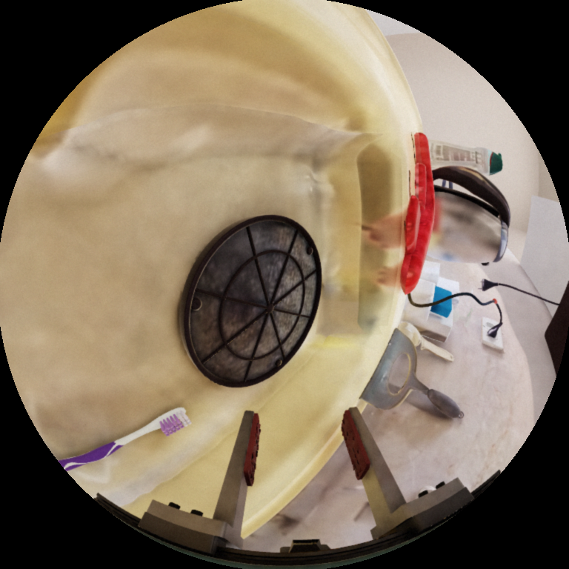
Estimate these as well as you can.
Find the distance between the round black disc at pixel (275, 275) and the camera. I need it in cm.
18.4 cm.
Do you think the grey squeegee at pixel (376, 387) or the black kettle cord at pixel (495, 329) is closer to the camera?
The grey squeegee.
Give the depth of the yellow sink basin at pixel (311, 87) relative to the camera. I need it in cm.
7.3 cm.
Give the depth of pixel (172, 449) relative to the camera. I need it in cm.
13.3 cm.
i need the depth for the steel kettle at pixel (461, 215)
I need it in cm.
23.8 cm.
Estimate depth: the red cloth at pixel (411, 264). I need it in cm.
21.0 cm.
